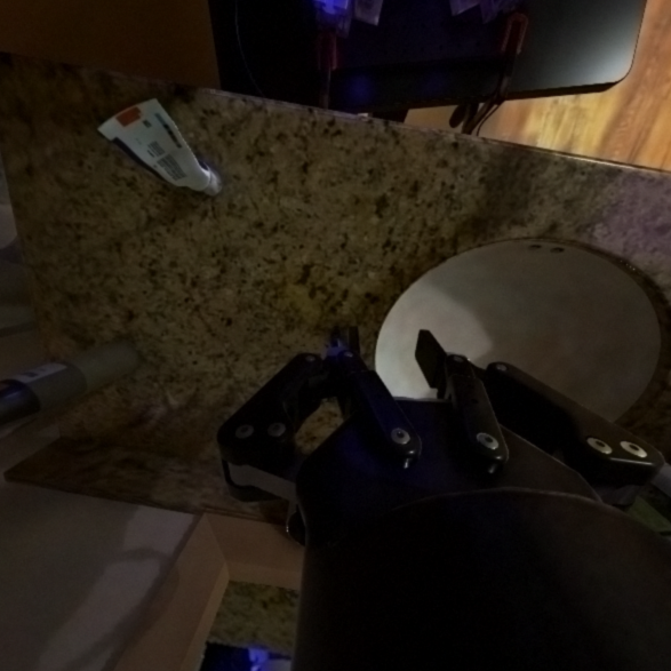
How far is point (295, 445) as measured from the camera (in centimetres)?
8.4

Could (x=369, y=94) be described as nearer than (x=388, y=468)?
No

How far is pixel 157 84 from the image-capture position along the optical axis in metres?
0.280

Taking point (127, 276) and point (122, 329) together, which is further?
point (122, 329)

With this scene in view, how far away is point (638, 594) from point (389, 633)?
0.029m

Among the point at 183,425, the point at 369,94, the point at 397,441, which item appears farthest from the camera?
the point at 183,425

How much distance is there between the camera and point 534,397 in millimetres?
100

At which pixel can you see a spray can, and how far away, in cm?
(52, 389), 28.9 cm

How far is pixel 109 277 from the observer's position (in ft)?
1.186

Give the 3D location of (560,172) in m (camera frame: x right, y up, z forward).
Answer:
(0.268, 0.195, 0.275)

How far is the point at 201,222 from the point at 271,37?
0.295 meters

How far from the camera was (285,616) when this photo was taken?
30.3 cm

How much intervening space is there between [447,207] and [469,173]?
43 millimetres

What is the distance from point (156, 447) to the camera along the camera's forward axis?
1.504 feet

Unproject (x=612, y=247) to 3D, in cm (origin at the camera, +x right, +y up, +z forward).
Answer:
(35.1, 11.4, 29.7)

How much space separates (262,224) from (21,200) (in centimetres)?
32.7

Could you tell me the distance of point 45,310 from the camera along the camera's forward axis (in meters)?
0.387

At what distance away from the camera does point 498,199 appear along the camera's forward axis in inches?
11.41
